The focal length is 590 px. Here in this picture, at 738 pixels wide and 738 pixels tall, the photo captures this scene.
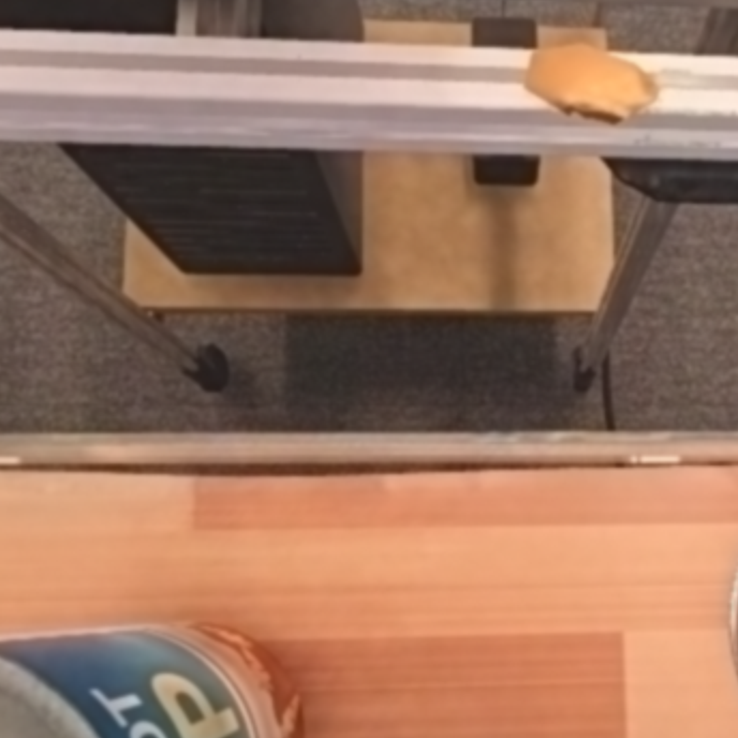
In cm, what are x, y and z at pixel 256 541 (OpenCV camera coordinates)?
(-2.8, 4.8, 16.5)

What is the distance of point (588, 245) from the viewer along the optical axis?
56.4 cm

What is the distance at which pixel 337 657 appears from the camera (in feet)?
0.489

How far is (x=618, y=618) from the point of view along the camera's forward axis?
13.7 cm

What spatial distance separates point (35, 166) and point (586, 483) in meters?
0.901

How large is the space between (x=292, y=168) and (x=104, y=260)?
0.460 meters

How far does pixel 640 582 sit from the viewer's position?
0.139 meters

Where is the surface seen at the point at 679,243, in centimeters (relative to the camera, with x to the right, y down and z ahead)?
(39.0, -15.2, 72.9)

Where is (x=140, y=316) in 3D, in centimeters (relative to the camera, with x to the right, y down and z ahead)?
(-18.1, -2.9, 62.1)

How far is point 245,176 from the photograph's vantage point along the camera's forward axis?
0.484 m

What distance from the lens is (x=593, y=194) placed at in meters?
0.581

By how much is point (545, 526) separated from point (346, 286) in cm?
45.9

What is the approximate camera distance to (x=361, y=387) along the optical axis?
741 millimetres

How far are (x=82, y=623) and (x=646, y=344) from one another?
2.211ft

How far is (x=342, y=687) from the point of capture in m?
0.146

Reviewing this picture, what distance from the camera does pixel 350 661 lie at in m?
0.148
